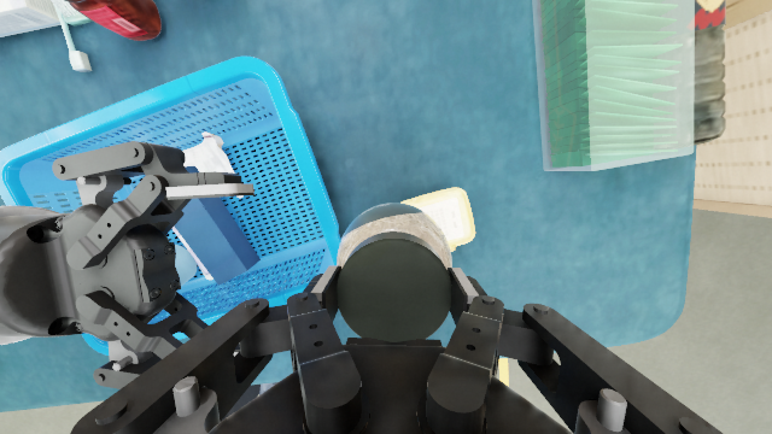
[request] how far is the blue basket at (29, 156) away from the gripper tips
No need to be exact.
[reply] 17 in
